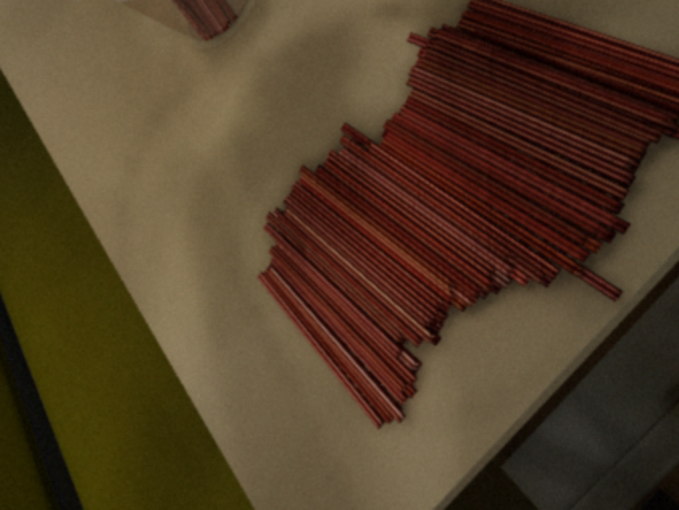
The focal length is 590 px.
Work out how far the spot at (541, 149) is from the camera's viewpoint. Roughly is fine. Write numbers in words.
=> Thirty centimetres.
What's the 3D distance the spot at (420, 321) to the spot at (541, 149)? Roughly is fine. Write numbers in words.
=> Eleven centimetres.
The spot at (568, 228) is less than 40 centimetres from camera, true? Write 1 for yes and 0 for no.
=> 1
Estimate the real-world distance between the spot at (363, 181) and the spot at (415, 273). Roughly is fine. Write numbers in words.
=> Seven centimetres.
